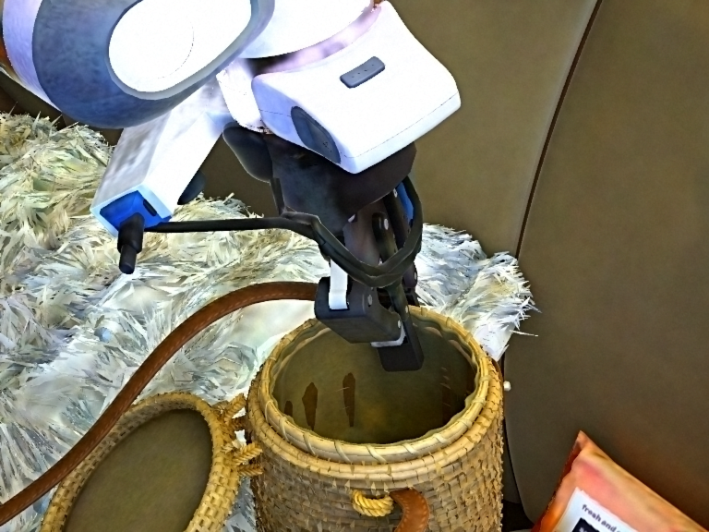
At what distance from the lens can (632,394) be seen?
1331 millimetres

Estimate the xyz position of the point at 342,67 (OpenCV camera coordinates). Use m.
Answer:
(-0.006, -0.090, 0.926)

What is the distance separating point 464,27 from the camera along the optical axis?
1.383m

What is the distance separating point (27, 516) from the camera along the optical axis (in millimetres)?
1209

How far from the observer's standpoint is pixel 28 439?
1.219 metres

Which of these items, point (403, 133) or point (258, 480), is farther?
point (258, 480)

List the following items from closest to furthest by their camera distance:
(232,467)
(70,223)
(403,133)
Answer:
(403,133)
(232,467)
(70,223)

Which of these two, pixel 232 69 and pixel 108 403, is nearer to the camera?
pixel 232 69

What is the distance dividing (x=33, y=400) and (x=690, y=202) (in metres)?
0.424

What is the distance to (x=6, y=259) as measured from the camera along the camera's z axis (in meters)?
1.354

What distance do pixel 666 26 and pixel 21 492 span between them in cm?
49.6

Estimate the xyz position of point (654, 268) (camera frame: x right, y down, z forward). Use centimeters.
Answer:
(19.1, 0.1, 128.9)

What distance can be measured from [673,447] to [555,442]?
0.416 feet

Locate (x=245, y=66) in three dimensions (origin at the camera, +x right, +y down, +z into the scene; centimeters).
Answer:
(-5.0, -9.2, 93.2)

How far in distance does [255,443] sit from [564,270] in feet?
1.288

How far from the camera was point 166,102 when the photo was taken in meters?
0.873

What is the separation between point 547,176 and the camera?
135.0 cm

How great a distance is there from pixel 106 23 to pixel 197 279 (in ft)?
1.710

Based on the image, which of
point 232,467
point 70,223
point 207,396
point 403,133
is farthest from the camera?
point 70,223

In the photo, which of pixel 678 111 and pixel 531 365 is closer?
pixel 678 111

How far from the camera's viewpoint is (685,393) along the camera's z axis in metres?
1.293

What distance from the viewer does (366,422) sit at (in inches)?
44.54

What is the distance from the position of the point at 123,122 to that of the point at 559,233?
0.527 m
